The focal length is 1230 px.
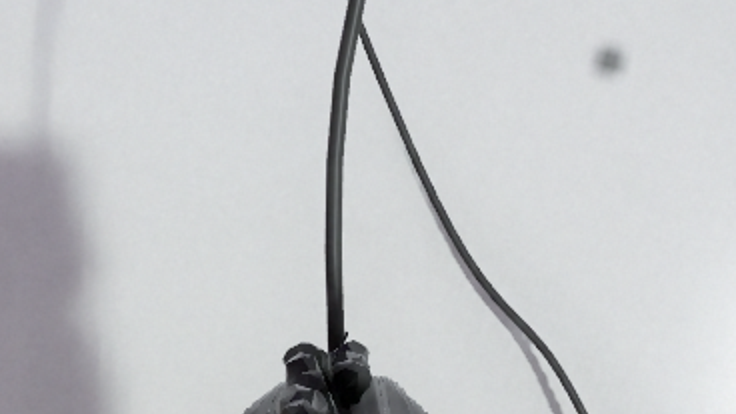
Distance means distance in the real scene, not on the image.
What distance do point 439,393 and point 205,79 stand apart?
0.052 metres

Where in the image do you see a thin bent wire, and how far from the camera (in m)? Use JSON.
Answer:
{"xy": [565, 377], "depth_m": 0.157}

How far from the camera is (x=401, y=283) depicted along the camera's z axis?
16.3 centimetres

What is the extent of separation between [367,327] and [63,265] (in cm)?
4.1

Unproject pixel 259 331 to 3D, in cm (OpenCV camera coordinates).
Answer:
(-1.4, 1.6, 16.3)

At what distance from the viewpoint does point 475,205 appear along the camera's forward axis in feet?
0.537

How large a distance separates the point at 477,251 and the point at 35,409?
6.2 centimetres

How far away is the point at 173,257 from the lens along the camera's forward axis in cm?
16.3

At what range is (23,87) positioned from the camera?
16.2cm

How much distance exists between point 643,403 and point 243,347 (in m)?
0.054

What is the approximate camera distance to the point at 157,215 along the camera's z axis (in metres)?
0.163

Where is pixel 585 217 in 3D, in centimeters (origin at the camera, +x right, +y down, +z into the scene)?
(2.9, 0.1, 16.4)

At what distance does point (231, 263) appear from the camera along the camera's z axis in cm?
16.3

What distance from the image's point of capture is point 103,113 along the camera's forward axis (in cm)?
16.2

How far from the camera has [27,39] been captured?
0.162 m
